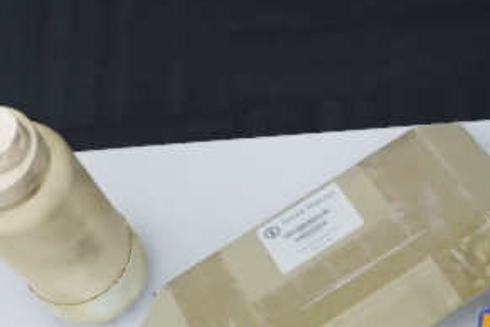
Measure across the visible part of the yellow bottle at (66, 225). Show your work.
True size ≈ 8.6 cm
Edges: (13, 269), (104, 195)
Size in pixels = √((104 − 13)² + (269 − 195)²) = 117 px
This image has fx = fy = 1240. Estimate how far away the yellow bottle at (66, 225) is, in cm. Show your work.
Depth = focal length × true size / size in pixels = 1240 × 8.6 / 117 = 91.1 cm
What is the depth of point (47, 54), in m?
2.056
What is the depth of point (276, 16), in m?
2.040
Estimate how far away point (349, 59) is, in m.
1.984
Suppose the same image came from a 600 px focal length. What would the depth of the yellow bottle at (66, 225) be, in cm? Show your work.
Depth = focal length × true size / size in pixels = 600 × 8.6 / 117 = 44.1 cm
